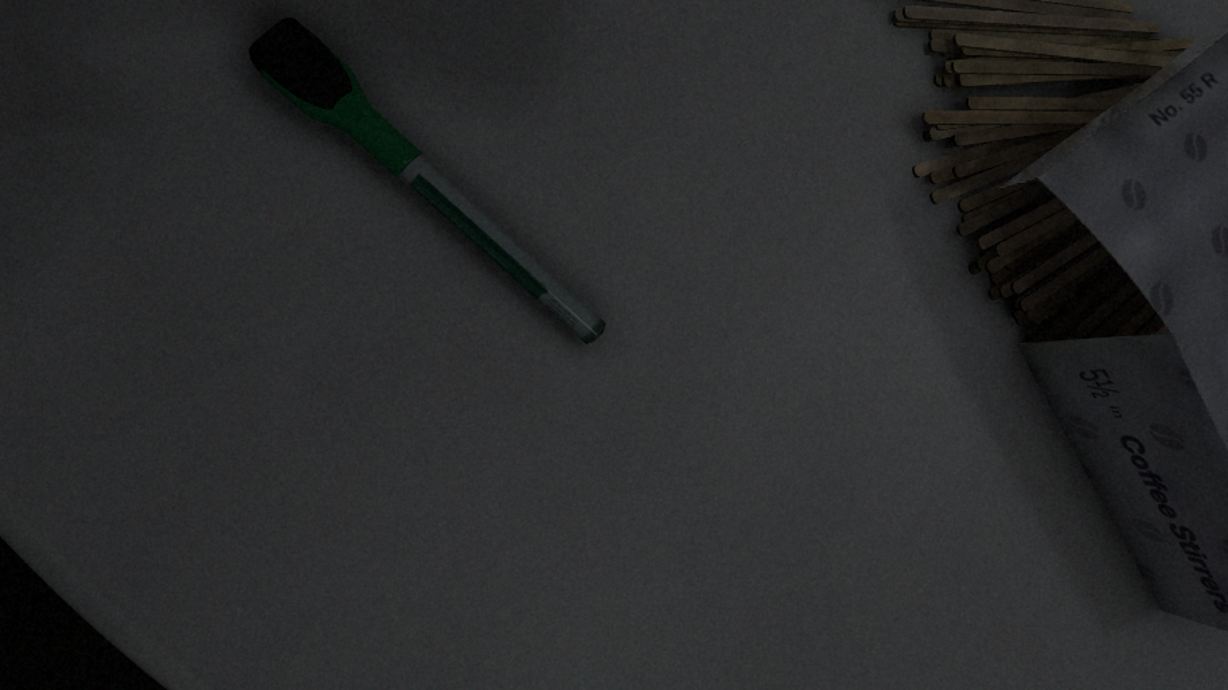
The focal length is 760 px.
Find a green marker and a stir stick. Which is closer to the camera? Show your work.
Green marker: pixel (445, 197), depth ≈ 22.1 cm
Stir stick: pixel (1096, 102), depth ≈ 32.1 cm
Comparison: 22.1 < 32.1
Answer: green marker
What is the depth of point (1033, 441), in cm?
31.0
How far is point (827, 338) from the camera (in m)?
0.277
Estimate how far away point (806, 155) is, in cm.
27.9
